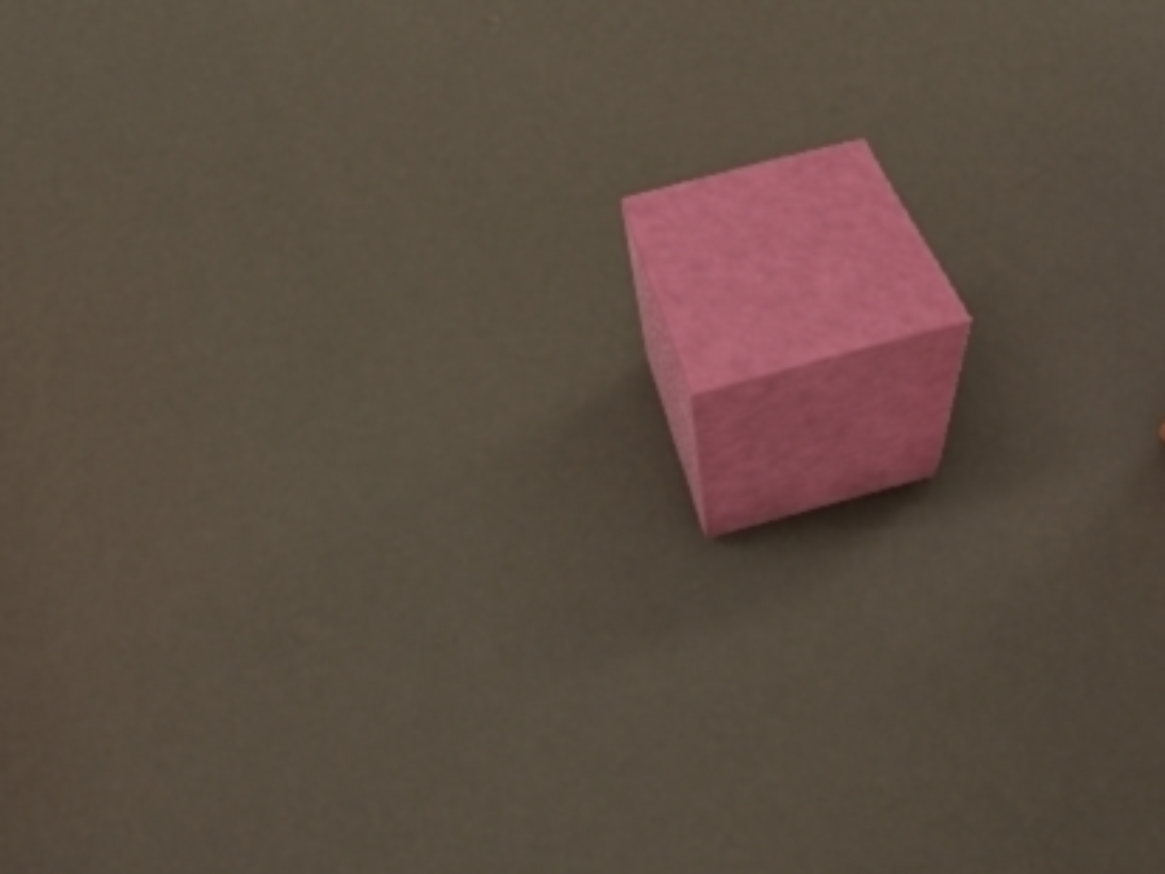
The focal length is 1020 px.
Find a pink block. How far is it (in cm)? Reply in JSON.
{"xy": [821, 281], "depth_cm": 22.2}
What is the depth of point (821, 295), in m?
0.22
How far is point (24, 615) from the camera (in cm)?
25.7
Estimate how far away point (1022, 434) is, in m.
0.27
